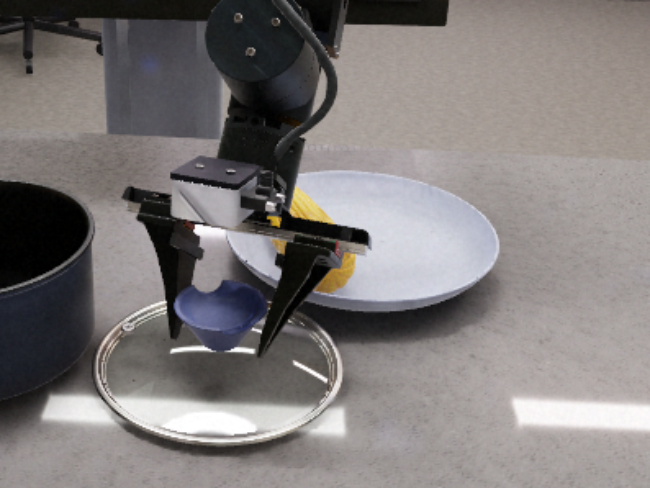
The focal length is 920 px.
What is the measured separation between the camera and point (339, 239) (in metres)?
0.601

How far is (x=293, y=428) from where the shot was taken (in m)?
0.569

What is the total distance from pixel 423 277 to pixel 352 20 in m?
0.421

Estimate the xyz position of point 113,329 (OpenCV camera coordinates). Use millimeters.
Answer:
(-151, 61, 647)

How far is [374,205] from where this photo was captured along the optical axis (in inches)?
33.13

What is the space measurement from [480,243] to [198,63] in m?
0.647

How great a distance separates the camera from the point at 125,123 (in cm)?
131.4

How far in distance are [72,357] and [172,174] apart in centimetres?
16.5

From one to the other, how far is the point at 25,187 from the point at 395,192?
339 millimetres

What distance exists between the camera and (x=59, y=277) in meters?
0.571

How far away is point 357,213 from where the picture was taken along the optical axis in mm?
827

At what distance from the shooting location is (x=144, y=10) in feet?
3.325

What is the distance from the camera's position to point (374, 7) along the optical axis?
1040 millimetres

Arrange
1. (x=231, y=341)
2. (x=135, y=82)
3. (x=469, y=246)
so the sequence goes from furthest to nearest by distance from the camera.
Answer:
(x=135, y=82), (x=469, y=246), (x=231, y=341)

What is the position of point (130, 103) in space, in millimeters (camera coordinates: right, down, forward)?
(-280, -201, 1300)

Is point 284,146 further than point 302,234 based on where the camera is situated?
No

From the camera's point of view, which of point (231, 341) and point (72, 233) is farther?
point (72, 233)
